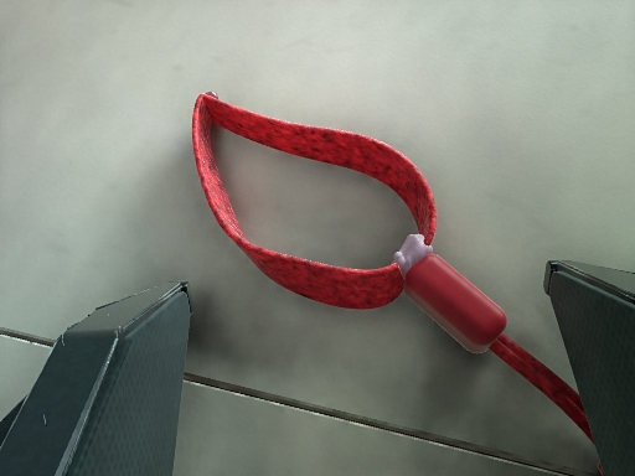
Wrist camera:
Is the gripper currently to the right of the spot at <289, 176>, so that it must move left?
Answer:
yes
how much do i slide the jaws over and up or down so they're lined up on the spot at <558, 22>
Give it in centimeters. Reply in plain English.
Answer:
The end effector points straight at the spot at <558, 22> after shifting 4.4 cm right and 3.0 cm up.
So how far away from us is the spot at <558, 22> in this picture, in centimeters? Reply in plain English.
Answer:
From where the picture was taken, the spot at <558, 22> is about 13.7 cm away.
How far ahead of your fingertips is the spot at <41, 50>, counting only the way the gripper faces, in centimeters? Reply in plain English.
Answer:
The gripper's remaining advance to be level with the spot at <41, 50> is 5.5 cm.
